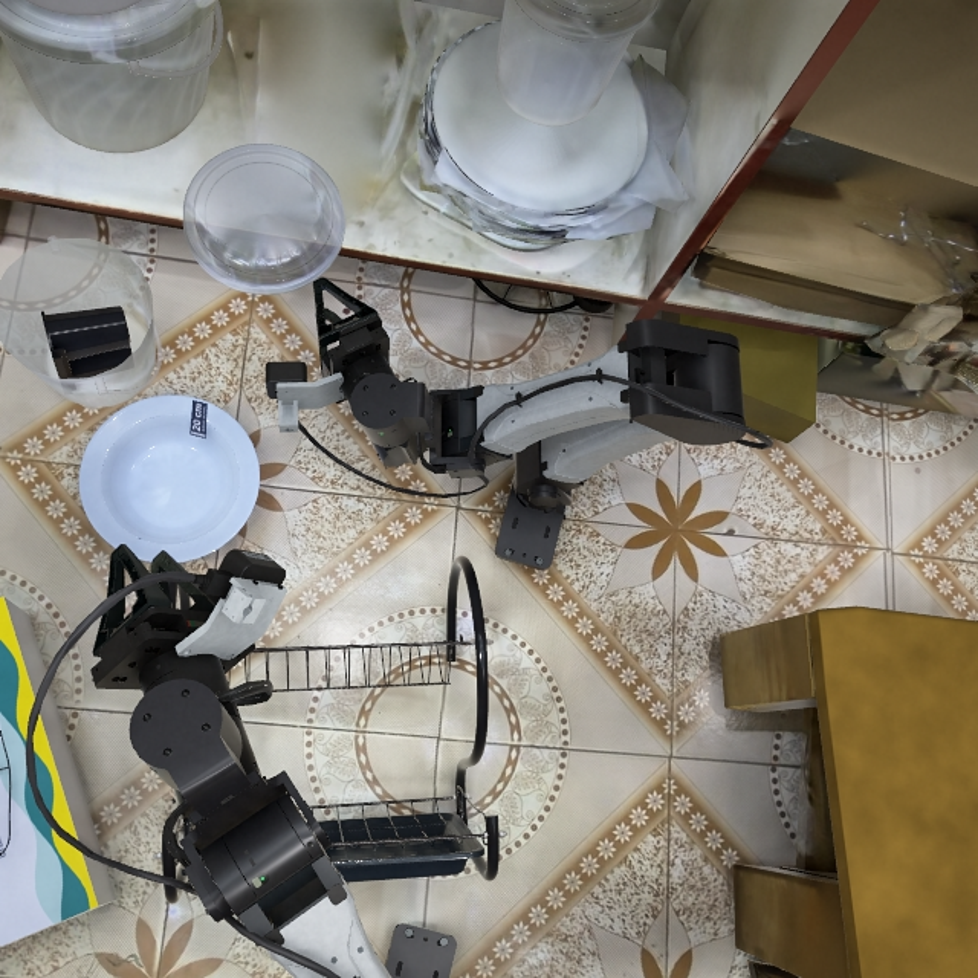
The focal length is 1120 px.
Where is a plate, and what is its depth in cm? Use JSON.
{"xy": [170, 474], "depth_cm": 131.5}
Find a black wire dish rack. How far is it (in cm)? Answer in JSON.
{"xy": [401, 858], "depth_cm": 104.9}
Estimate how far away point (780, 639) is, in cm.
118.9
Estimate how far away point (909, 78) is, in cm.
102.8
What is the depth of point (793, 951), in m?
1.144
